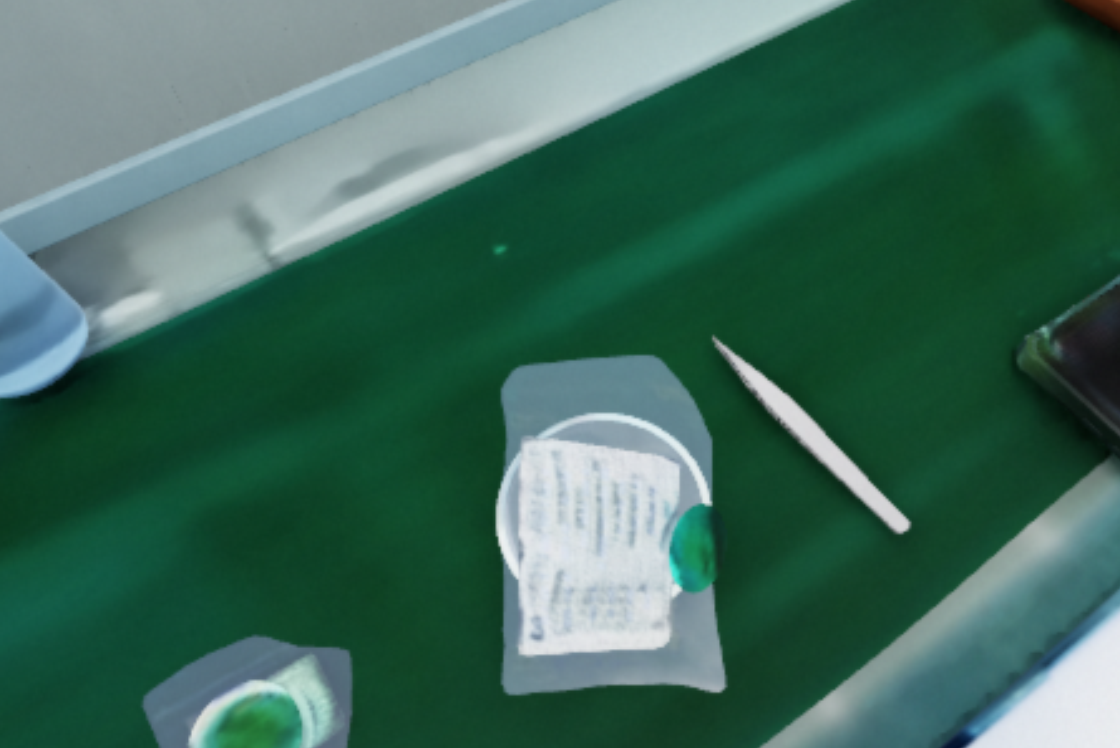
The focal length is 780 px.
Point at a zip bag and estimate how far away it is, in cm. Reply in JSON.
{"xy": [575, 613], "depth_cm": 24.3}
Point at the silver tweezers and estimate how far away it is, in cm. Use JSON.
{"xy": [806, 434], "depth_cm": 32.3}
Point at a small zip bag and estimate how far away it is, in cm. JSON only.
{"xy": [247, 698], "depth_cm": 27.9}
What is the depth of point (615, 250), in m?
0.38
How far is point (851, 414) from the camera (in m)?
0.33
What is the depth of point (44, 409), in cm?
34.5
